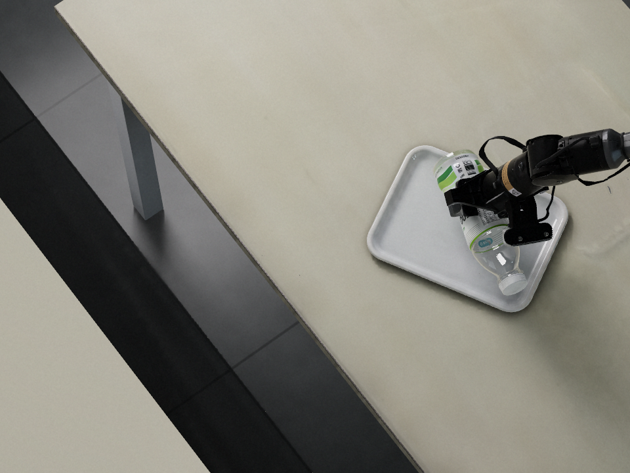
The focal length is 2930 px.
Estimate the distance between the camera and the spot at pixel 316,118. Measure in m. Answer in JSON.
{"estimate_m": 4.42}
What distance is the spot at pixel 537,94 from the camera at? Measure in m. Answer in JSON.
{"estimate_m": 4.43}
Guess how far the spot at pixel 499,127 is from the lens. Measure in m. Answer in JSON.
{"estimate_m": 4.41}
depth of the spot at pixel 483,282
Measure in m. Answer in JSON.
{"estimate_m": 4.31}
Estimate the camera's range to the spot at pixel 576,419. Measure in m. Answer in JSON.
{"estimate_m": 4.23}
Estimate how far from the lens the spot at pixel 527,38 is. Measure in m. Answer in JSON.
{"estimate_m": 4.46}
